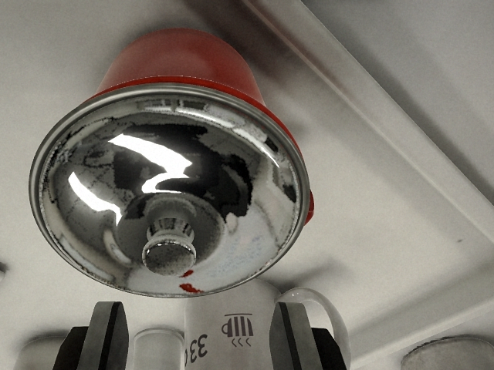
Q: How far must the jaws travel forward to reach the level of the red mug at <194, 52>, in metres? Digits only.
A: 0.08
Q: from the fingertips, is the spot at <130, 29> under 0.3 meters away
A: yes
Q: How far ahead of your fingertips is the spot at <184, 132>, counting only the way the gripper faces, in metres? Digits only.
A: 0.03
